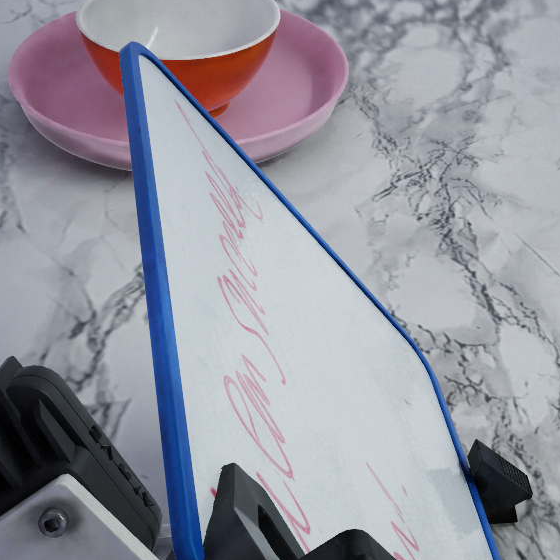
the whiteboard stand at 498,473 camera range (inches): 24.8
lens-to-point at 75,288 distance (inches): 31.1
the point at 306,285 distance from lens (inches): 23.6
